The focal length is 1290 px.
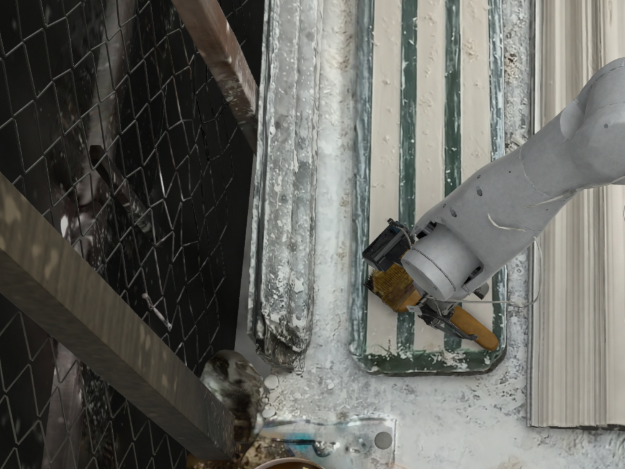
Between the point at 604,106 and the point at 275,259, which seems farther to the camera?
the point at 275,259

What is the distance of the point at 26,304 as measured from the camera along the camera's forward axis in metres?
1.286

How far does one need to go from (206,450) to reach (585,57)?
82.3 centimetres

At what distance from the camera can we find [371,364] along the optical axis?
6.099 ft

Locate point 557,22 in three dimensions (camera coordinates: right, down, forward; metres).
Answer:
(0.383, -0.331, 2.022)

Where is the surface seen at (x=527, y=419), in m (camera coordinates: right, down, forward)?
(0.299, 0.256, 1.794)

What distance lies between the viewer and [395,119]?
2.003m

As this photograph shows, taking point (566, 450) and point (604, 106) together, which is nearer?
point (604, 106)

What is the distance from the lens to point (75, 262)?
4.316 ft

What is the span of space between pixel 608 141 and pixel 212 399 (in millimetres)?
714

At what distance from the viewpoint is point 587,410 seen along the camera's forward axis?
1.766 m

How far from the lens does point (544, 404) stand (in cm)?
179.6

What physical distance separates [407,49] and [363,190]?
24.8cm

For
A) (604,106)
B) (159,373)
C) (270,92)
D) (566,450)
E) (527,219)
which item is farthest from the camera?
(270,92)

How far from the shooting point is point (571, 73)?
198.2 cm

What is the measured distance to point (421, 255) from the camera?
5.118 feet

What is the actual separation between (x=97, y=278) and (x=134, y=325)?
12.8 centimetres
